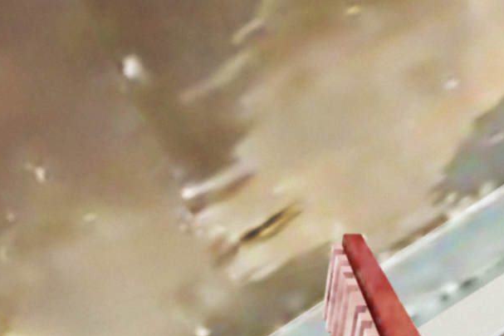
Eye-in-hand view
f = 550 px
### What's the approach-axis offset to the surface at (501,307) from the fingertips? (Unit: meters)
About 0.061 meters

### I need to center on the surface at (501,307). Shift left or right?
Right

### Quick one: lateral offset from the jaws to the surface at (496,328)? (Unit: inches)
Right: 4.7 inches

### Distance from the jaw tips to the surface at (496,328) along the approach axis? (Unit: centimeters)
About 5.1 centimeters

